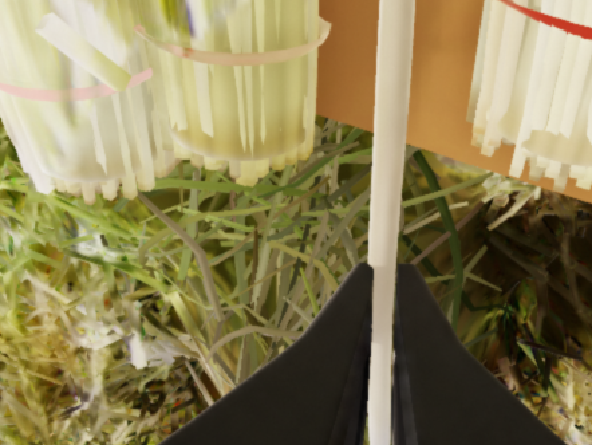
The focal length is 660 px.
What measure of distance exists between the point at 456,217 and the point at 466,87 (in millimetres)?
218

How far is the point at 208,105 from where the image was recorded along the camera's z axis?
192mm

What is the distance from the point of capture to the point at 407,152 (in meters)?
0.383

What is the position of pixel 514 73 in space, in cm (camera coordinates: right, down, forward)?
(5.6, -3.8, 15.9)

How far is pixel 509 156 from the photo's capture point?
20.7 centimetres

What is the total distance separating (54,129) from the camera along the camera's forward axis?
19.8cm

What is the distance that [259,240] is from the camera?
37.6 centimetres

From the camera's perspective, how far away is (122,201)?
39.7 cm

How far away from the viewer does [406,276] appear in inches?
4.15

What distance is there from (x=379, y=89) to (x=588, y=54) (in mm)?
76

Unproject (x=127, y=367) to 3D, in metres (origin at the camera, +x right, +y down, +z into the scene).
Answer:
(-0.119, 0.104, 0.450)

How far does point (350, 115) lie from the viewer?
0.741ft
